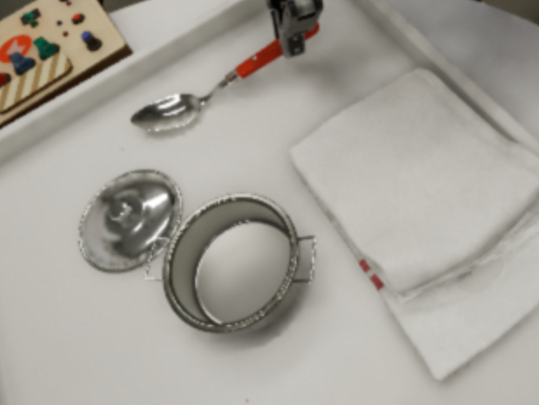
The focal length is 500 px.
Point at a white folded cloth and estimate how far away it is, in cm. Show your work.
Location: (423, 142)
Opposite edges: (372, 94), (521, 319)
Size in the image = √((521 − 372)² + (319 − 94)²) = 270 px
Actual size ≈ 20.3 cm
Distance from the camera = focal length × actual size / size in the image = 500 × 20.3 / 270 = 37.6 cm
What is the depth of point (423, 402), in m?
0.317
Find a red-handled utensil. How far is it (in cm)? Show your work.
Location: (166, 116)
Opposite edges: (141, 128), (282, 54)
Size in the image = √((282 − 141)² + (128 − 54)²) = 159 px
Actual size ≈ 14.5 cm
Distance from the camera = focal length × actual size / size in the image = 500 × 14.5 / 159 = 45.6 cm
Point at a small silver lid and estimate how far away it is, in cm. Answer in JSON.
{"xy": [109, 247], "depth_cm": 40.3}
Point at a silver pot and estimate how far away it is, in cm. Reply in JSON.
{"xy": [236, 253], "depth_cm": 38.9}
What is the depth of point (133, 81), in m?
0.496
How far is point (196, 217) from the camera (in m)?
0.370
